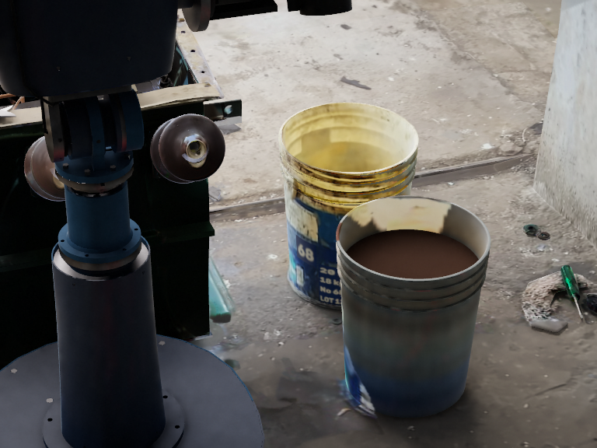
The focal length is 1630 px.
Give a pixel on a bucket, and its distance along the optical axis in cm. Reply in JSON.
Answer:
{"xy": [424, 295], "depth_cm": 313.3}

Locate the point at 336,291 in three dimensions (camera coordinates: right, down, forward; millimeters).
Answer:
(85, 149, 3621)

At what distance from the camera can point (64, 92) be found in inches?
95.71

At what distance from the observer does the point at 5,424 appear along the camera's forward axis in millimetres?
2894

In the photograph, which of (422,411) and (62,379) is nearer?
(62,379)

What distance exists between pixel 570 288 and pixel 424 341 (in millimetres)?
589

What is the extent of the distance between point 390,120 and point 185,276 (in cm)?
62.3

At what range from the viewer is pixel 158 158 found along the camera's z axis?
3064 millimetres

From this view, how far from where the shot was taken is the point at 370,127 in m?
3.688

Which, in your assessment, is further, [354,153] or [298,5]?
[354,153]

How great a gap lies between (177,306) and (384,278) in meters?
0.503

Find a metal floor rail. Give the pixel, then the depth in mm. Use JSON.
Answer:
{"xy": [427, 181], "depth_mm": 4093}

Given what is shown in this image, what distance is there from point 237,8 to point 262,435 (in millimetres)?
783

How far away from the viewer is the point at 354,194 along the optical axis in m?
3.459

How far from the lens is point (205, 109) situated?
3193 mm

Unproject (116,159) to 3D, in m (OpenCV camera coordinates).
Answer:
(-0.287, -0.102, 2.578)

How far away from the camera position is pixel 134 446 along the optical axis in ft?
9.212

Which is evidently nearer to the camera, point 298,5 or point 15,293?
point 298,5

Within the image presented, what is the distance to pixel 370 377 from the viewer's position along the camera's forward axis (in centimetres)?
329.4

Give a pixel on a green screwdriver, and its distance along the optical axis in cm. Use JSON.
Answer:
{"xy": [565, 270], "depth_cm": 371.6}

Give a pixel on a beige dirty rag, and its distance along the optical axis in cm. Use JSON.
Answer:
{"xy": [549, 285], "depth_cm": 369.3}
